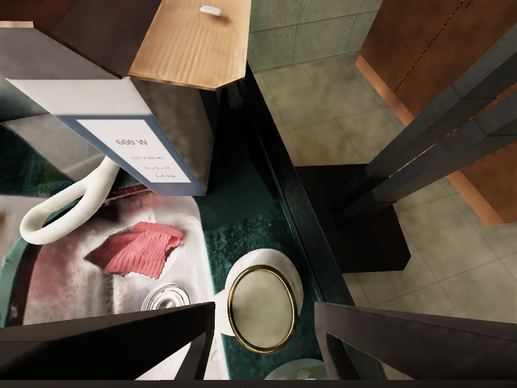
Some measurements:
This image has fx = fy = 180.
Q1. Tell me the sideways offset of the white loop handle at 99,184 relative to the end effector. Tell me briefly.
A1. Looks like 265 mm left.

Q2. What is the depth gap between the gripper fingertips and the white loop handle at 99,184, along the approach direction only? Tell me briefly.
A2. Close to 200 mm.

Q3. Tool tip moves 550 mm along its heading. Still short of the pink cloth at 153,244 afterwards?
A3. no

Q4. How far is point 39,23 from the fingertips, broken down into sideways, up-down and forward-back? Answer in a sentence.
A4. 181 mm left, 203 mm up and 36 mm forward to get there.

Q5. am i left of the pink cloth
A5. no

Q6. Is point 185,253 located on the left relative to the gripper in this image?
A6. yes

Q7. Point 70,199 sits on which side of the fingers, left or right? Tell me briefly.
A7. Left!

Q8. How far is point 70,199 beyond where the jaws currently end, along the gripper axis? Tell me briefly.
A8. Around 209 mm to go.

